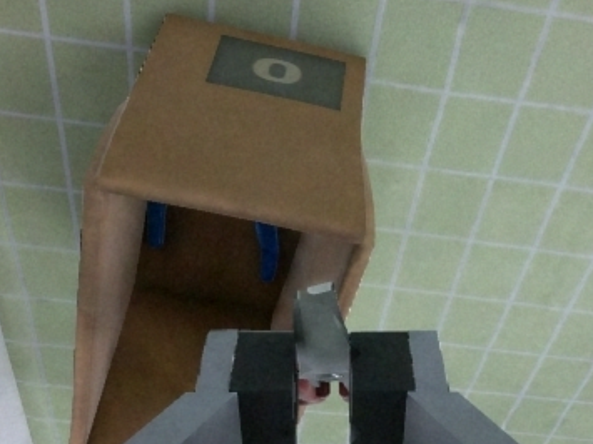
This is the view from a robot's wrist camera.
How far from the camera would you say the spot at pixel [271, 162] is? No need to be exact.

about 0.28 m

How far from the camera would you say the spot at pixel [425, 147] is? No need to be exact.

about 0.40 m

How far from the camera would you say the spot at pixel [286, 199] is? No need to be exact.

about 0.27 m

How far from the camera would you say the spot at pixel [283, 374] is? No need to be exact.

about 0.11 m

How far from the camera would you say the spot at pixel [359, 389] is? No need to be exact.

about 0.11 m

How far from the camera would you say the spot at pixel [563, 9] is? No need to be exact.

about 0.35 m

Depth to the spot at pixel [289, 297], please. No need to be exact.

about 0.42 m

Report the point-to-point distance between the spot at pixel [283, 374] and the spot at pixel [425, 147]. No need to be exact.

about 0.30 m

